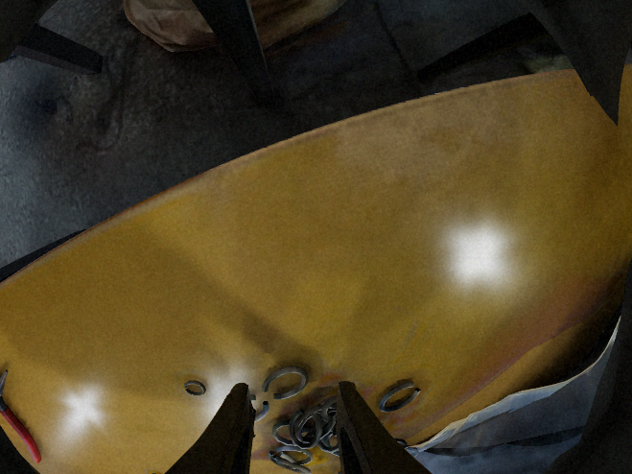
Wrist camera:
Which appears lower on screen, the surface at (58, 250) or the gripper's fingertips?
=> the gripper's fingertips
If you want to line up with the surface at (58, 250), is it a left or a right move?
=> left
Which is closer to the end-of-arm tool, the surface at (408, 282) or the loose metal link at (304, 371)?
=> loose metal link at (304, 371)
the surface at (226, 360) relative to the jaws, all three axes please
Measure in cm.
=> left by 2.4 / up by 0.6 / forward by 1.1
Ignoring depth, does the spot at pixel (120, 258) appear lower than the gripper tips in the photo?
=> no
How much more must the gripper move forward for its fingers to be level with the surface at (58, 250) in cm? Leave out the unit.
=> 1.5
